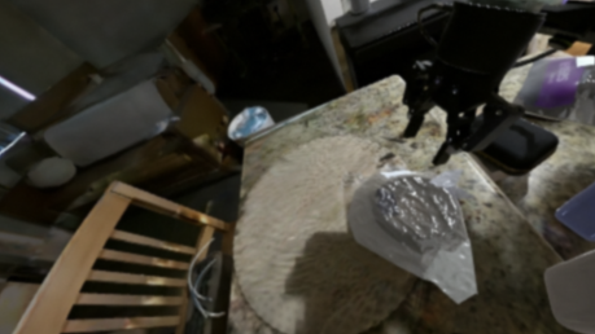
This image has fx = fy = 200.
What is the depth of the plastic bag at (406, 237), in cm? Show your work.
Real span: about 15.9 cm
Endpoints: (355, 240), (467, 235)
Span in pixels = sqrt((467 - 355)^2 + (240 - 235)^2) = 112 px
Distance = focal length * real span / span in pixels = 200 * 15.9 / 112 = 28.4 cm
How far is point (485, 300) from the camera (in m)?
0.26
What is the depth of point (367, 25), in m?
1.30
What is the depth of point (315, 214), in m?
0.40
